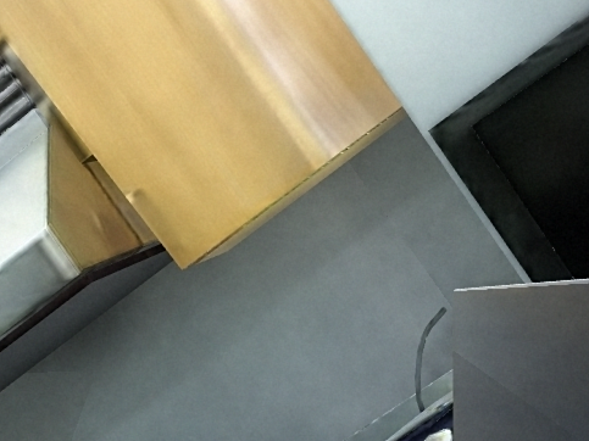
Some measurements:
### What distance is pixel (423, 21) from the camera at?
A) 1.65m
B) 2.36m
A) 1.65m

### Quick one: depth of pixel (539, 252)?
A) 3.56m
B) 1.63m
B) 1.63m

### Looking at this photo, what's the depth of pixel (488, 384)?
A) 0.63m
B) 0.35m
B) 0.35m

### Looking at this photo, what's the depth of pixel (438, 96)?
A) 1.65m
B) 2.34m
A) 1.65m

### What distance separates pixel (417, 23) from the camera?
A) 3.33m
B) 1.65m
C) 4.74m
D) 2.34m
B) 1.65m

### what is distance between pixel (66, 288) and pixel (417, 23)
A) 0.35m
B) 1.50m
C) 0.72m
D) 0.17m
C) 0.72m

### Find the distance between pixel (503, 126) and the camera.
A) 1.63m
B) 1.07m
A) 1.63m

